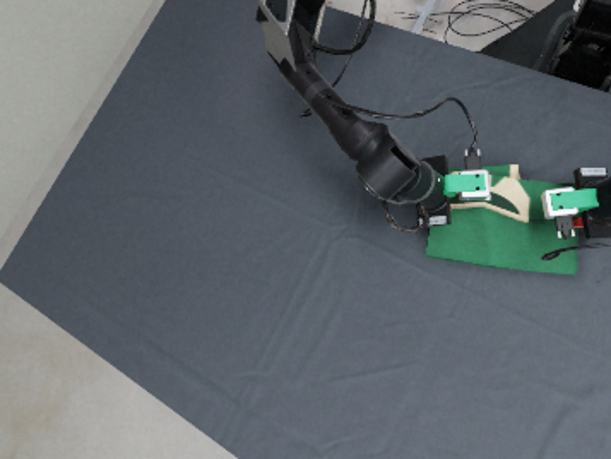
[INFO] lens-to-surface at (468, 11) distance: 189.7 cm
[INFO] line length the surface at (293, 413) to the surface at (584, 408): 46.9 cm
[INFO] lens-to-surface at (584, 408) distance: 67.3 cm
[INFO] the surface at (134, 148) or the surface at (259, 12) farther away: the surface at (134, 148)
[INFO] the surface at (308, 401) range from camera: 79.1 cm
